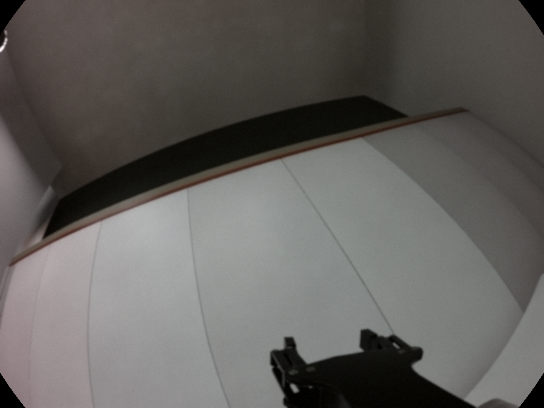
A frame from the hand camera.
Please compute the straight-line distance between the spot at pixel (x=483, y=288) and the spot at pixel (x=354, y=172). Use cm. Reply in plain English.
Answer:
Straight-line distance, the spot at pixel (x=483, y=288) to the spot at pixel (x=354, y=172): 57.8 cm.
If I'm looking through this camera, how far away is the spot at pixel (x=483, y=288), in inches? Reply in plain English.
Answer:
The spot at pixel (x=483, y=288) appears at a camera distance of 14.3 in.
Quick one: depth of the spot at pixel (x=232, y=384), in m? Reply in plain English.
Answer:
The depth of the spot at pixel (x=232, y=384) is 0.339 m.
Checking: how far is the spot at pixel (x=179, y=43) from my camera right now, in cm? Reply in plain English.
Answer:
The z-distance from the camera to the spot at pixel (x=179, y=43) is 132.8 cm.
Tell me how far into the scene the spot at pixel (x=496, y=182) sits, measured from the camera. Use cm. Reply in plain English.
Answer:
The spot at pixel (x=496, y=182) has a depth from the camera of 60.5 cm.
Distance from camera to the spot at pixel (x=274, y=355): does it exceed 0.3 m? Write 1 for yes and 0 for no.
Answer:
0
